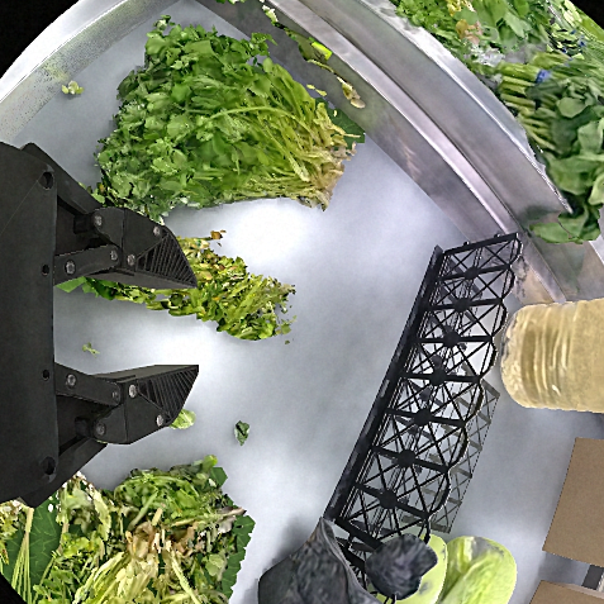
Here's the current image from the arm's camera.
To center the cilantro plant at 186,81 on the tool axis, the gripper moves 3.2 cm to the left and 19.5 cm up.
The alignment correction needed for the black plastic lattice divider at 394,374 in the gripper frame is 13.7 cm to the right and 4.7 cm down.
The axial distance from the jaws to the cilantro plant at 186,81 is 3.5 cm.
For the TCP to aim directly at the point at 491,152, the required in-plane correction is 27.1 cm to the right and 22.7 cm up.
The z-distance from the camera to the point at 407,585 is 24.5 cm.
Measured left/right from the fingertips, the point at 299,196 sits 3.9 cm to the right.
